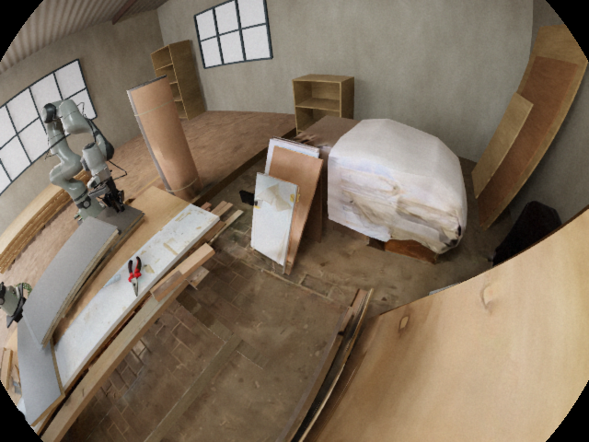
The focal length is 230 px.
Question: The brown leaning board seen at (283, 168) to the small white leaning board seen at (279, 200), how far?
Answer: 19.8 cm

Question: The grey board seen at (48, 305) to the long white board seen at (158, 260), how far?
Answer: 56.3 cm

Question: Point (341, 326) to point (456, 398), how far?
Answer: 75.5 cm

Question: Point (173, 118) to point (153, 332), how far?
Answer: 171.2 cm

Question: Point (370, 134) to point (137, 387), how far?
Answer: 219.8 cm

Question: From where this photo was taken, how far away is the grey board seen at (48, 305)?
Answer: 48.5 cm

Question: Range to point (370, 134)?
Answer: 126.1 cm

